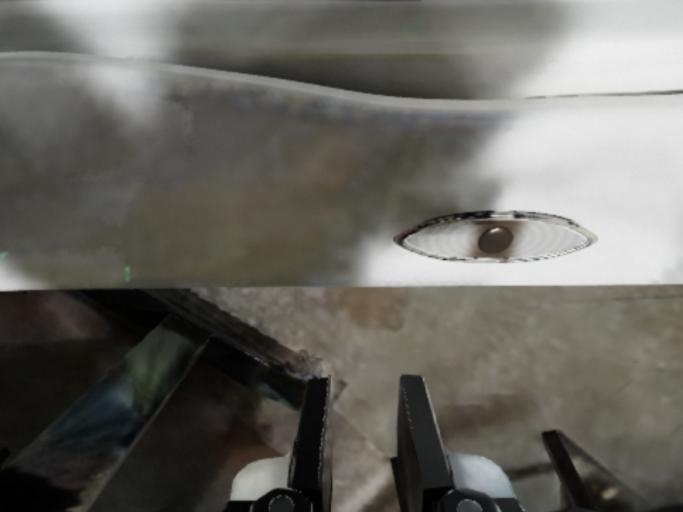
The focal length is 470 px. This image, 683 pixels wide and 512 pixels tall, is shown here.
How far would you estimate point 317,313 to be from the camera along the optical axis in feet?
3.778

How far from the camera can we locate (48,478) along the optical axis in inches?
21.22

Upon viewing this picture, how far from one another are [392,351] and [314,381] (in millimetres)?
1074

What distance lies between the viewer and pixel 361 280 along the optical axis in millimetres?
261

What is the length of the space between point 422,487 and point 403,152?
14.1 centimetres

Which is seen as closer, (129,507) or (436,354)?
(436,354)

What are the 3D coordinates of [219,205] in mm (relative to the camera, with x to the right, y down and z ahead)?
(-58, -24, 227)

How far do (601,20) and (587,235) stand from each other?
3.81 inches

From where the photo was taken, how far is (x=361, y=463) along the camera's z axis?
4.077 feet

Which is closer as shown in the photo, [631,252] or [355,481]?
[631,252]

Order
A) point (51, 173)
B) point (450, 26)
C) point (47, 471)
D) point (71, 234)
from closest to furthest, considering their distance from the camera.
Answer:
1. point (450, 26)
2. point (51, 173)
3. point (71, 234)
4. point (47, 471)

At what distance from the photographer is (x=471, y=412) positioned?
120.4 cm

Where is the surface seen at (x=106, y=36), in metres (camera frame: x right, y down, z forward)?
(-0.092, -0.086, 0.188)

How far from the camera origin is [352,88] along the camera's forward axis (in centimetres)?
20.4

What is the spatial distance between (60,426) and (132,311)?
41.6 centimetres

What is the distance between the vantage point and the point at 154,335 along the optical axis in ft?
2.958

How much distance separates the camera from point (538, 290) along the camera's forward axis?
113.0 cm
